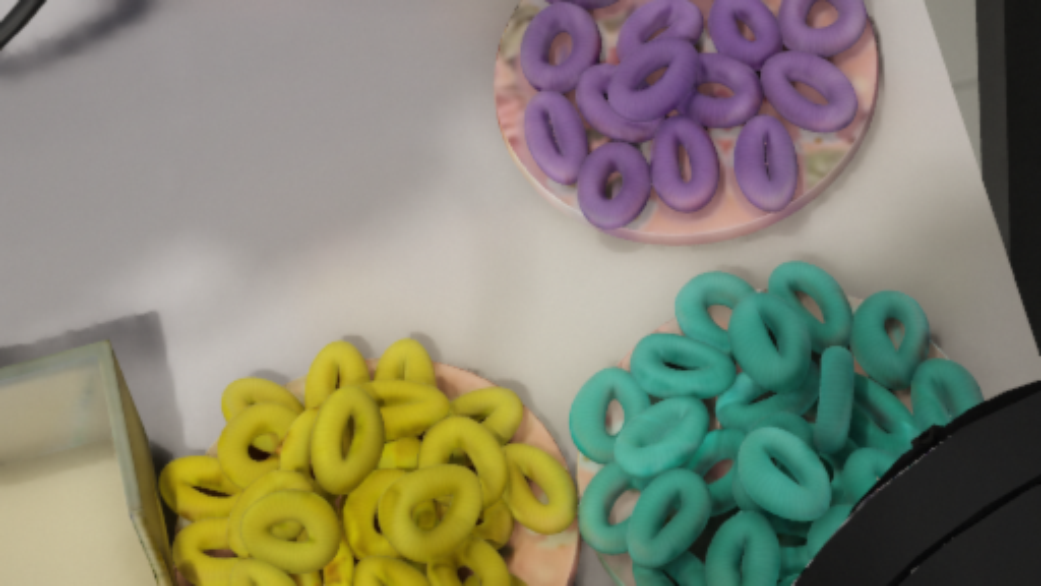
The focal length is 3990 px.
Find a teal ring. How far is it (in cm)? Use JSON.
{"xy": [657, 434], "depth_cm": 97.8}
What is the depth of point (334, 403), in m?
0.973
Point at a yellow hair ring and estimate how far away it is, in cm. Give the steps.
Location: (332, 434)
Edge pixels: (348, 386), (348, 494)
Apparent size = 494 − 386 = 108 px
True size ≈ 2.7 cm
Depth = focal length × true size / apparent size = 3990 × 2.7 / 108 = 99.8 cm
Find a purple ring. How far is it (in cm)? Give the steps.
Location: (680, 66)
Edge pixels: (618, 114), (690, 42)
Apparent size = √((690 − 618)² + (114 − 42)²) = 102 px
True size ≈ 2.7 cm
Depth = focal length × true size / apparent size = 3990 × 2.7 / 102 = 105.6 cm
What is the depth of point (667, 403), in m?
0.982
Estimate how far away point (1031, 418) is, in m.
0.356
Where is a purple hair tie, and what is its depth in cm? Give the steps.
Location: (818, 121)
Edge pixels: (762, 68), (855, 115)
Apparent size = √((855 − 762)² + (115 − 68)²) = 104 px
True size ≈ 2.8 cm
Depth = focal length × true size / apparent size = 3990 × 2.8 / 104 = 107.4 cm
